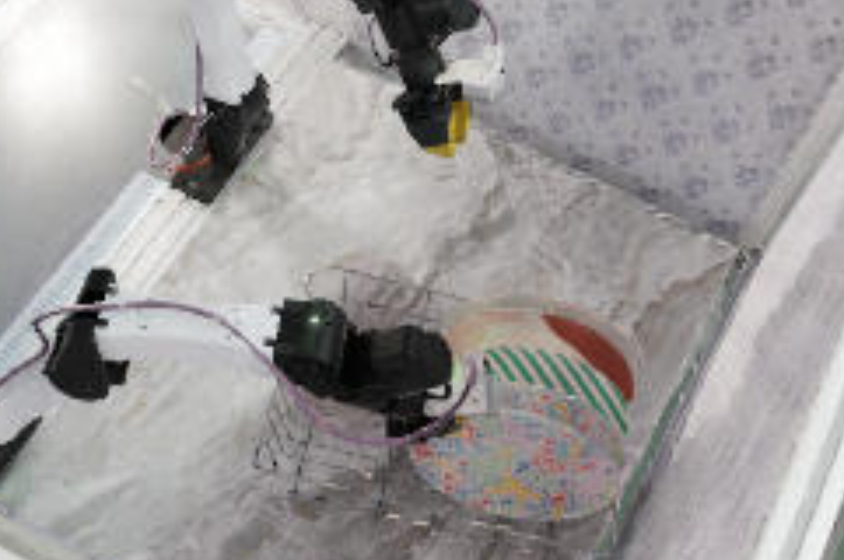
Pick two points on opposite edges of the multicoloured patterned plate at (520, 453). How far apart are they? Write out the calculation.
Real size ~ 25.1 cm
Edge pixels: (409, 453), (619, 474)
Apparent size = sqrt((619 - 409)**2 + (474 - 453)**2) = 211 px
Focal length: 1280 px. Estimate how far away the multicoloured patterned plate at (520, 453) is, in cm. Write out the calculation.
Depth = focal length * real size / apparent size = 1280 * 25.1 / 211 = 152.3 cm
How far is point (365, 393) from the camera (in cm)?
128.9
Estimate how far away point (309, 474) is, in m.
1.672
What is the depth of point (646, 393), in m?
1.784
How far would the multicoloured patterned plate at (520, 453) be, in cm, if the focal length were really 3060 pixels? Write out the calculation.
Depth = focal length * real size / apparent size = 3060 * 25.1 / 211 = 364.0 cm
